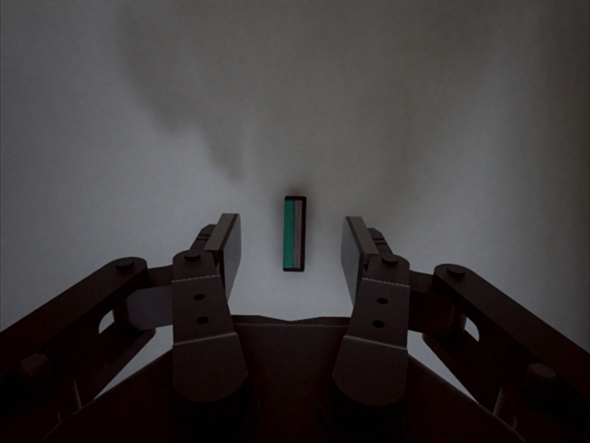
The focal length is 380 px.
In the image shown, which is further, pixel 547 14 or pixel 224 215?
pixel 547 14

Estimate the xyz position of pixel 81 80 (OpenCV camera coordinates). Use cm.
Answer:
(-11.0, -7.2, 19.5)

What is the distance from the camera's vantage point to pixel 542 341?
3.32 inches

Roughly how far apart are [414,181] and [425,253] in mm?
38

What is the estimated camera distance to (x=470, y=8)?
0.20 m

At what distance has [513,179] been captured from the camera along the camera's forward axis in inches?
7.80

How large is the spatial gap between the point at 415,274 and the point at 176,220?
128 mm

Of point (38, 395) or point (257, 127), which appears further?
point (257, 127)

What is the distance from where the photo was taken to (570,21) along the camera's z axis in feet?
0.64

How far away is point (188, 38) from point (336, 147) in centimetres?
9.4

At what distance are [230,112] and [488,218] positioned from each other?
0.14 metres

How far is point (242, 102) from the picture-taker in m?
0.20

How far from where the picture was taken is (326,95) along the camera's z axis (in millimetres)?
196

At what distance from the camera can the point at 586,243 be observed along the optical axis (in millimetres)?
199

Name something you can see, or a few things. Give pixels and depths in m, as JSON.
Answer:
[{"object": "blade cartridge", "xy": [292, 234], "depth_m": 0.194}]

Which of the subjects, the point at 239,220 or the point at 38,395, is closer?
the point at 38,395

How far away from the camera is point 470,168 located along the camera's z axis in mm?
198

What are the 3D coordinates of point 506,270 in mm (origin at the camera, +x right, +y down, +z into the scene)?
(111, 26, 200)
